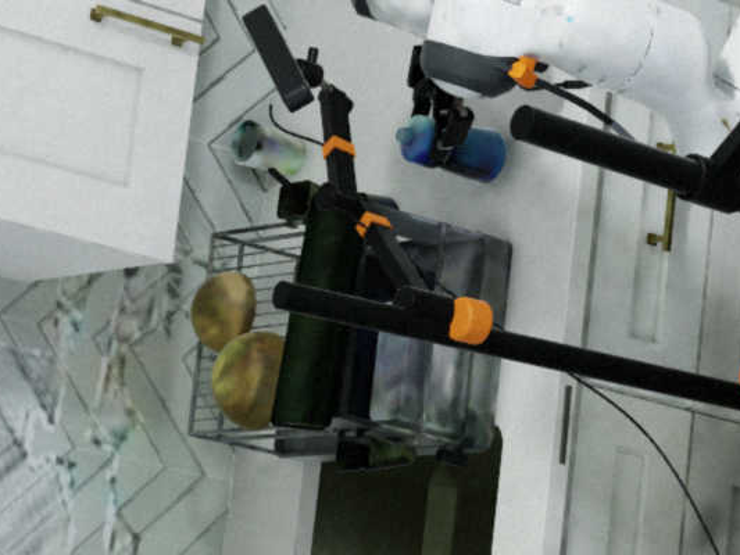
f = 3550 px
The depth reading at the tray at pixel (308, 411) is 4.34m.
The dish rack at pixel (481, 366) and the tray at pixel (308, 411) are 0.23m apart.
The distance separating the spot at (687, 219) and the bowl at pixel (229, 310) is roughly 0.60m.
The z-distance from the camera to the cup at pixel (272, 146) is 4.81m.
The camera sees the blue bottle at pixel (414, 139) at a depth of 4.43m.
